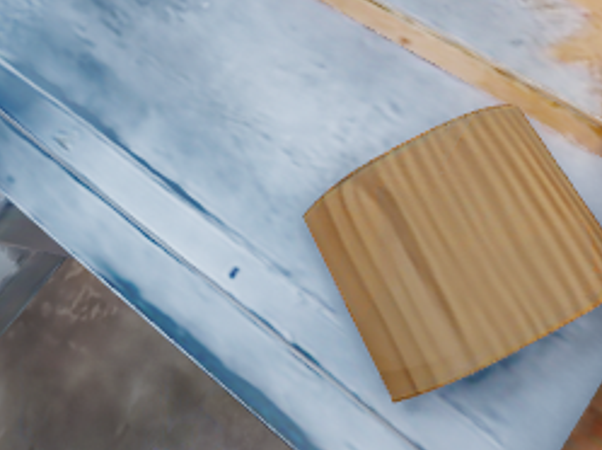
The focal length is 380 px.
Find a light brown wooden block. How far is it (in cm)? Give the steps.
Pixel: (462, 218)
Endpoints: (346, 304), (575, 189)
Size in pixels = √((575 - 346)² + (304 - 189)²) = 256 px
Actual size ≈ 12.0 cm
Distance from the camera = focal length × actual size / size in pixels = 380 × 12.0 / 256 = 17.8 cm
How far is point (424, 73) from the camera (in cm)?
21.4
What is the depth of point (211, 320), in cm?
19.9
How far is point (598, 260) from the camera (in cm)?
16.5
